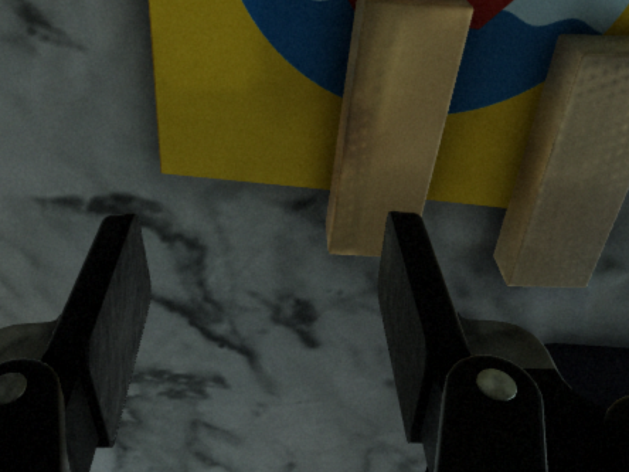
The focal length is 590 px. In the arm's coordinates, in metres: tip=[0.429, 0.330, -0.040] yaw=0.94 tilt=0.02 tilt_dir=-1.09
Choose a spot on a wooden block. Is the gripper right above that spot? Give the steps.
Wooden block: at (405, 41)
Where the gripper would land: (269, 122)
Gap right in the picture ≈ 0.032 m
Gap up in the picture ≈ 0.028 m
Picture right, in the arm's axes = (cos(yaw), sin(yaw)) = (cos(0.94), sin(0.94)) = (0.590, 0.808)
Picture up, in the arm's axes = (-sin(yaw), cos(yaw)) = (-0.808, 0.590)
Move = gap right × picture right + gap up × picture up = 0.032 × (0.590, 0.808) + 0.028 × (-0.808, 0.590) = (-0.004, 0.042) m
New position = tip + move = (0.429, 0.330) + (-0.004, 0.042) = (0.425, 0.372) m
Length of the move = √((-0.004)² + 0.042²) = 0.042 m
Lined up (within 0.02 m)? 0.042 ≥ 0.02, so no
